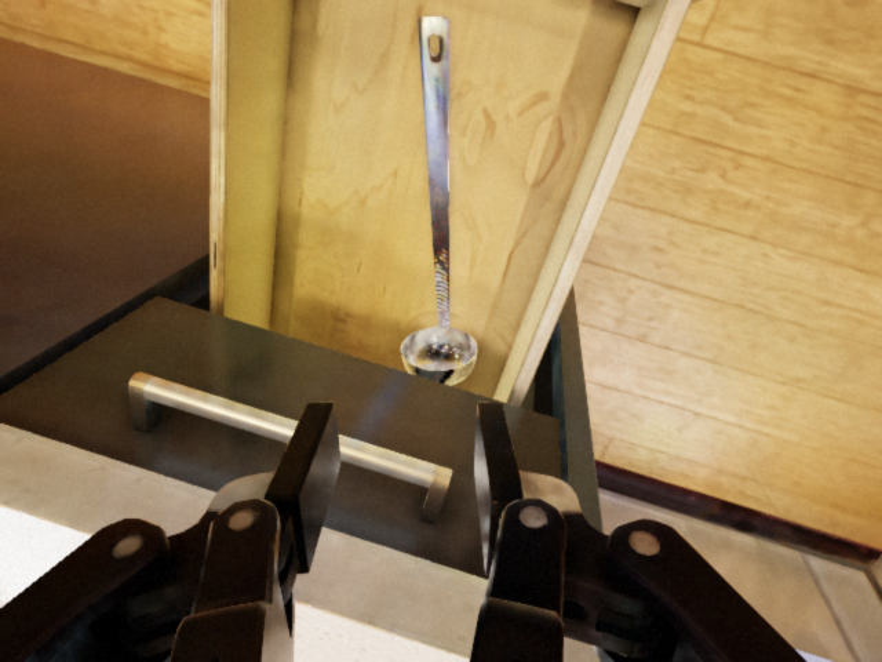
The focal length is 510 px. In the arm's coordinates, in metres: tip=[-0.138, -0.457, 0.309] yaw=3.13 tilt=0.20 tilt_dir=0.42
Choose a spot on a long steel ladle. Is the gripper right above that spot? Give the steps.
Long steel ladle: at (419, 349)
Going straight down, the gripper lands at: (497, 178)
Error right in the image ≈ -0.065 m
Error up in the image ≈ -0.161 m
Image right, in the arm's axes = (cos(yaw), sin(yaw)) = (cos(3.13), sin(3.13)) = (-1.000, 0.012)
Image up, in the arm's axes = (-sin(yaw), cos(yaw)) = (-0.012, -1.000)
Move = error right · image right + error up · image up = -0.065 · (-1.000, 0.012) + (-0.161) · (-0.012, -1.000) = (0.067, 0.160) m
Goal = tip + move = (-0.138, -0.457) + (0.067, 0.160) = (-0.071, -0.297) m
Distance to move = √(0.067² + 0.160²) = 0.173 m
Lined up (within 0.02 m)? 0.173 ≥ 0.02, so no
